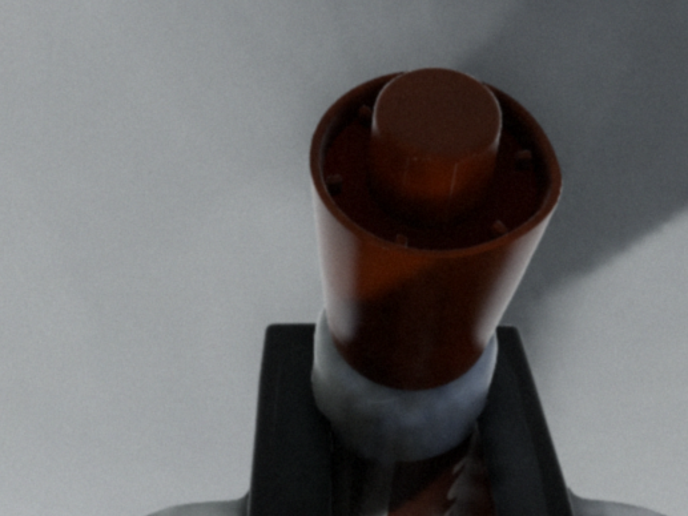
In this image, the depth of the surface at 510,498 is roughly 4.0 inches.
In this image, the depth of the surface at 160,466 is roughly 7.3 inches.
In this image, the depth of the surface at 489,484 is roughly 4.1 inches.
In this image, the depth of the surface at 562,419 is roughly 6.9 inches.
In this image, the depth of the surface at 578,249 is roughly 5.6 inches.
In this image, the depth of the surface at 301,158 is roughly 5.1 inches.
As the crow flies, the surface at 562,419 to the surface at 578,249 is 1.6 inches.
